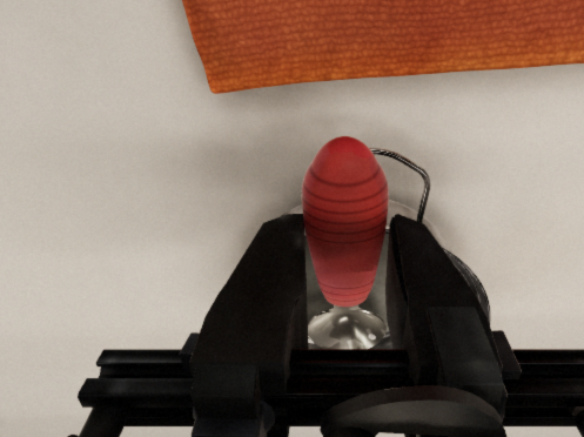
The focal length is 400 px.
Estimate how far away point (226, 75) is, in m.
0.120
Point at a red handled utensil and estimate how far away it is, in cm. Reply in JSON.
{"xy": [350, 249], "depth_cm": 11.2}
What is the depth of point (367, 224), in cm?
10.2
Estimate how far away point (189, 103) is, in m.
0.134
